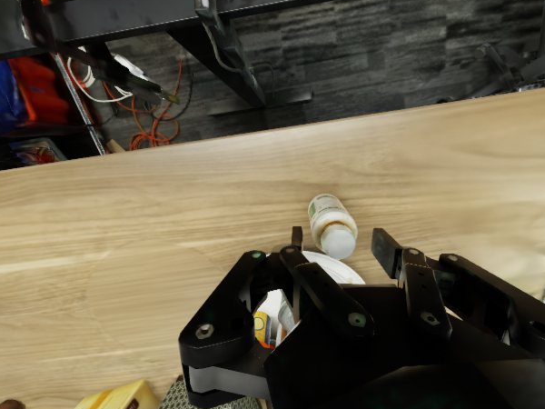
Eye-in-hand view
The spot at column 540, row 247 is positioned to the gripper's right.
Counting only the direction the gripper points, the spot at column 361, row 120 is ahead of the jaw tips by ninety millimetres.
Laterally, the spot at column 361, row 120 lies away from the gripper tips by forty-two millimetres to the right.
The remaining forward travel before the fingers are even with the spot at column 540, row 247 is eighty-six millimetres.
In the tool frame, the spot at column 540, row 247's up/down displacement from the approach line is sixty millimetres down.
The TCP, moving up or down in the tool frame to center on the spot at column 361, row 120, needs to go one hundred millimetres up.
